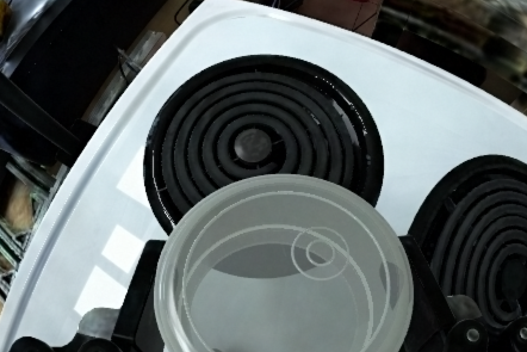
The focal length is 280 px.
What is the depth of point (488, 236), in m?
0.163
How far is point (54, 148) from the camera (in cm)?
38.6
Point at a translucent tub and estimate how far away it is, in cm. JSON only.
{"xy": [228, 281], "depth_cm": 6.9}
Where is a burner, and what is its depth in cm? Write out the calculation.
Location: (258, 152)
Edge pixels: (162, 151), (344, 122)
Span in pixels = √((344 − 162)² + (151 − 122)²) = 184 px
Actual span ≈ 14.4 cm
Depth = focal length × actual span ÷ span in pixels = 280 × 14.4 ÷ 184 = 21.9 cm
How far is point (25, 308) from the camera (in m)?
0.161
